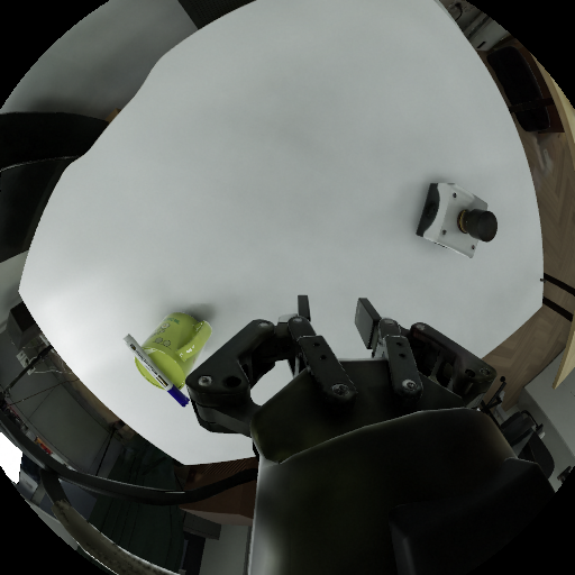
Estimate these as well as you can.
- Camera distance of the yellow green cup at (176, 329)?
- ~30.8 cm
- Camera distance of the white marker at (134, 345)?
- ~24.8 cm
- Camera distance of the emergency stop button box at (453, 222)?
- ~22.7 cm
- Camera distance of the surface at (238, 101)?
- ~22.8 cm
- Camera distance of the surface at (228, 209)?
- ~28.6 cm
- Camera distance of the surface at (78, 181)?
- ~25.8 cm
